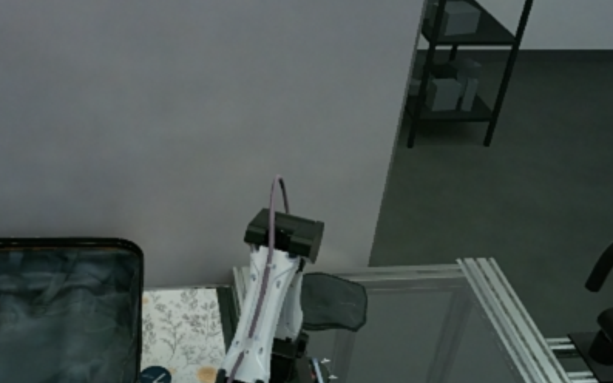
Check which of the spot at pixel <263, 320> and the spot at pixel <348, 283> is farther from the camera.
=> spot at pixel <348, 283>
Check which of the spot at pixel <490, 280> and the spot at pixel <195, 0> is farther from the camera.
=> spot at pixel <490, 280>
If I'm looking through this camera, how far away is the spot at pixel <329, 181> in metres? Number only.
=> 1.50
